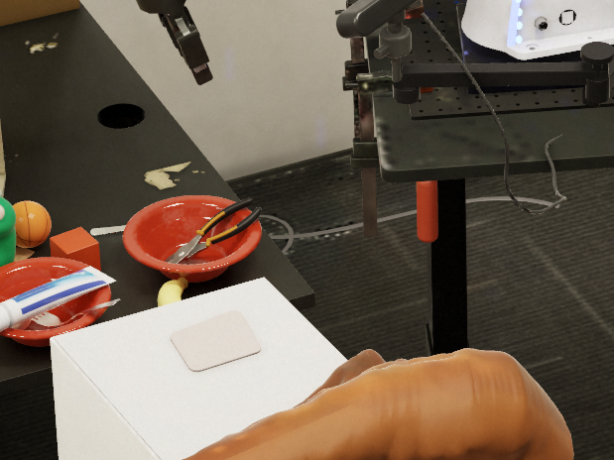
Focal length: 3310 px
what is distance between the surface at (555, 426) and the surface at (11, 138)
[a] 2.40 m [b] 1.39 m
[b]
Need the farther of the surface at (30, 144) and the surface at (594, 72) from the camera.
[a] the surface at (30, 144) [b] the surface at (594, 72)
[a]
Taking 10 m as the threshold, is the surface at (11, 138) beyond it from the camera?
[a] No [b] Yes
[a]
Does the camera see the surface at (215, 277) from a shorter distance than the surface at (555, 426)?
[a] Yes [b] No
[b]
Could you tell me how far apart the surface at (594, 72) and the surface at (215, 277) really are?
[a] 0.11 m [b] 0.21 m [c] 0.40 m [d] 0.78 m
[d]
